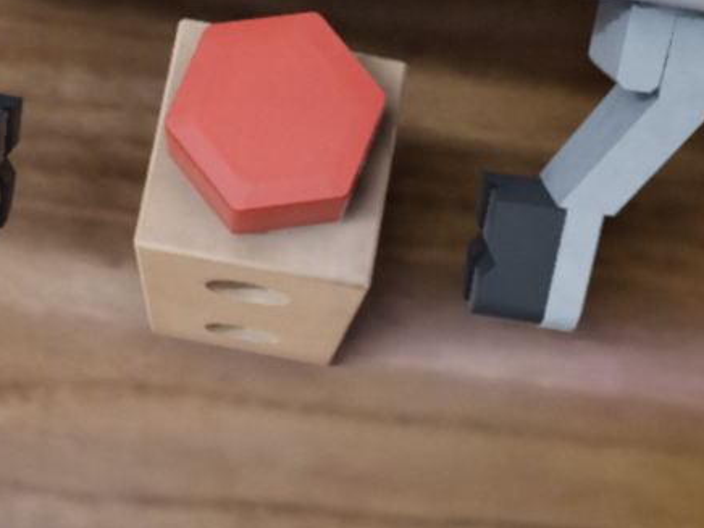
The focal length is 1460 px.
the red hexagonal block located at (264, 121) depth: 6.6 in.
measured depth of the spot at pixel (446, 243): 9.6 in.
the spot at pixel (341, 368) depth from viewpoint: 9.4 in.
